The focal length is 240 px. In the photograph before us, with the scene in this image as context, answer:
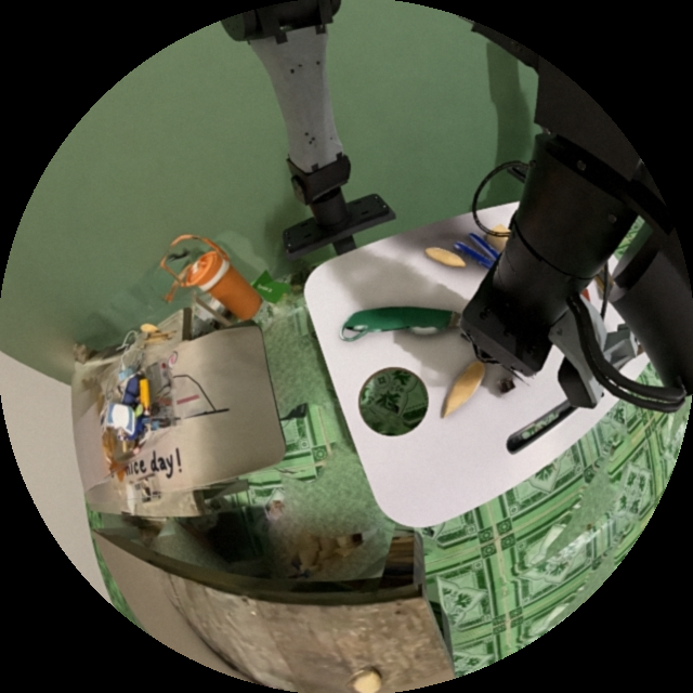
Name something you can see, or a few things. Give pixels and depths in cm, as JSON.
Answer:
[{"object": "blue handled cutting pliers", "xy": [480, 257], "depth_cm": 29.3}, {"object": "leaf shaped wooden carving", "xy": [462, 384], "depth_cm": 23.7}, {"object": "orange water bottle", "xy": [253, 305], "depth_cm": 59.3}, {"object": "beige rectangular panel", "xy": [246, 420], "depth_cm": 32.8}, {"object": "green utility knife", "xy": [394, 315], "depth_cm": 28.7}, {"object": "black slot strip", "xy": [519, 440], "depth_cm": 20.3}]

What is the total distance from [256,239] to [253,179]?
0.186 meters

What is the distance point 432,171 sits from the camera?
1.636ft

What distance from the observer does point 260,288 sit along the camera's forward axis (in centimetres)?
75.7

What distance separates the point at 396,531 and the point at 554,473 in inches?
14.68

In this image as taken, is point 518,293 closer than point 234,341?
Yes

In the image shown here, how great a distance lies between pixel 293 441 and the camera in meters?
0.529

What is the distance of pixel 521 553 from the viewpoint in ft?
0.927

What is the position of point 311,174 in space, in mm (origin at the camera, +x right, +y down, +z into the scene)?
(-46, -223, 256)

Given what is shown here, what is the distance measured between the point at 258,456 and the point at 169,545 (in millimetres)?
749

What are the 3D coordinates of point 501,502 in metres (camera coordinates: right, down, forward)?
(0.324, 0.326, 0.354)

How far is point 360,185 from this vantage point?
51.8 centimetres

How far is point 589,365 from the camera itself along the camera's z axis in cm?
6.7

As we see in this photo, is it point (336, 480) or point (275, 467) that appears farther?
point (275, 467)

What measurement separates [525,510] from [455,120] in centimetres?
90.7

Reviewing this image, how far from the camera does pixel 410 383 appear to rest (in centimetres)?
51.3

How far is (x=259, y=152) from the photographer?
1.243 feet

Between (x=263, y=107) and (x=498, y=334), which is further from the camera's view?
(x=263, y=107)
